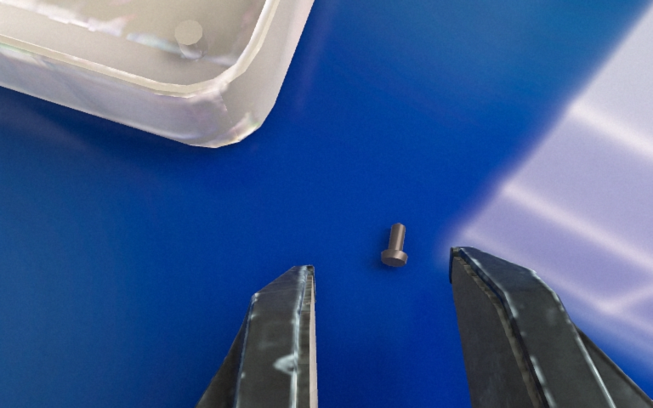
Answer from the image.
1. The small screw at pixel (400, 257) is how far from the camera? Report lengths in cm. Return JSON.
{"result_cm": 12.1}
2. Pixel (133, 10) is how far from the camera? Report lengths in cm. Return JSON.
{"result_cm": 14.0}
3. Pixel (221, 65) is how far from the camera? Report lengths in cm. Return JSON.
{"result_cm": 13.6}
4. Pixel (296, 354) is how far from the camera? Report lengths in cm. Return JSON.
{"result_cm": 7.0}
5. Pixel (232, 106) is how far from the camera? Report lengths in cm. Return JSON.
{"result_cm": 11.6}
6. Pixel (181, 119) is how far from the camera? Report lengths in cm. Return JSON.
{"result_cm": 11.7}
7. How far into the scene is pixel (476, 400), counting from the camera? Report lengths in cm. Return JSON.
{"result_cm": 8.9}
